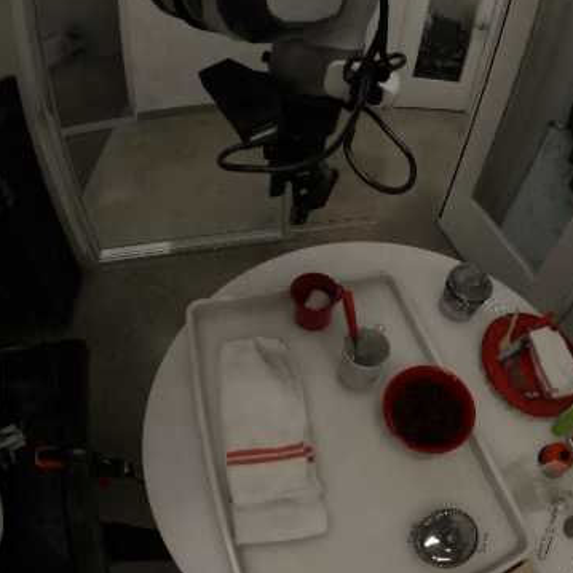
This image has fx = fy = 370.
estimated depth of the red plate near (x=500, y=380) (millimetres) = 613
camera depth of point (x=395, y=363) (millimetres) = 666
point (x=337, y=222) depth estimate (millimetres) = 2047
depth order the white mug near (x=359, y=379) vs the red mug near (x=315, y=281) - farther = red mug
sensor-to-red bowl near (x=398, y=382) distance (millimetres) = 589
